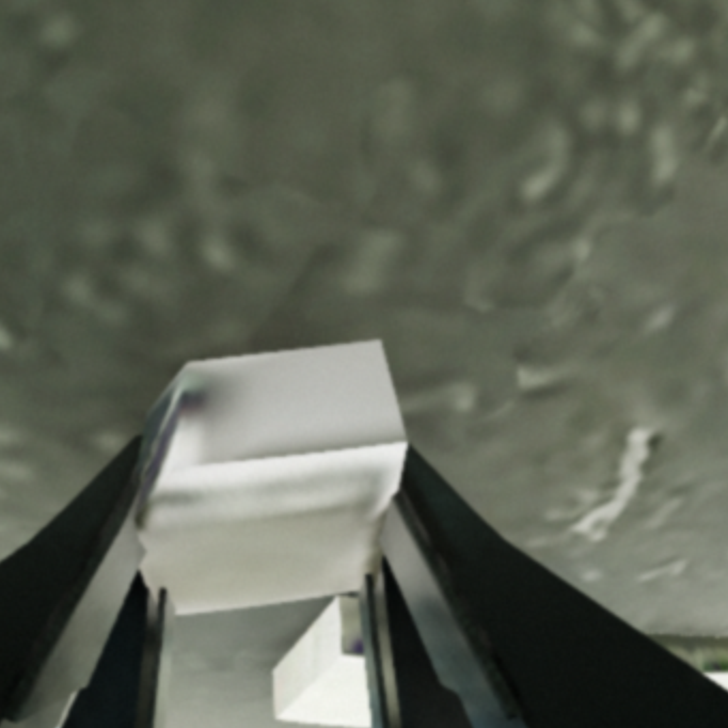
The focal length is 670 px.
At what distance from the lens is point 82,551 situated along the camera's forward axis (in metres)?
0.061

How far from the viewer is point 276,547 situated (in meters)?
0.081

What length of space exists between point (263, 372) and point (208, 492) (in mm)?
18

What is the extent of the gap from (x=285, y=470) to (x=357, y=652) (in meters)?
0.072

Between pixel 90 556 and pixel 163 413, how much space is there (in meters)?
0.027

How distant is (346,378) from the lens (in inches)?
3.27

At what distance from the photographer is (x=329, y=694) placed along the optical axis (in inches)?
5.48

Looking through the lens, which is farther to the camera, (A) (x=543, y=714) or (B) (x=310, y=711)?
(B) (x=310, y=711)

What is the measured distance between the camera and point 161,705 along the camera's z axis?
81 mm

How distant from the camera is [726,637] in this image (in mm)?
196

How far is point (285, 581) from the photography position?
0.090m

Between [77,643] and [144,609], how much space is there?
0.035m

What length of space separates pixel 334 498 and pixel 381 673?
28 millimetres

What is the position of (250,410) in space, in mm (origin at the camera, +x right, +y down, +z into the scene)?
(-13, 6, 79)

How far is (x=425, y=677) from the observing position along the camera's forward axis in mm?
83

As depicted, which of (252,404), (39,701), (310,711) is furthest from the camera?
(310,711)

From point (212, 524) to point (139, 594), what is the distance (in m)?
0.022

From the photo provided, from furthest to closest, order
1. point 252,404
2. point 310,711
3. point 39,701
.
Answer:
point 310,711
point 252,404
point 39,701

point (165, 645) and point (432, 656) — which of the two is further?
point (165, 645)

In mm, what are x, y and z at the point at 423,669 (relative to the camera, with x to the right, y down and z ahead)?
(9, 41, 84)

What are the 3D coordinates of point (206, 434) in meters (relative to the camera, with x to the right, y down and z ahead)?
(-0.018, 0.008, 0.076)

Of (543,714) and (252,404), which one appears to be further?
(252,404)

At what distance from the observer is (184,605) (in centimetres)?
9.2
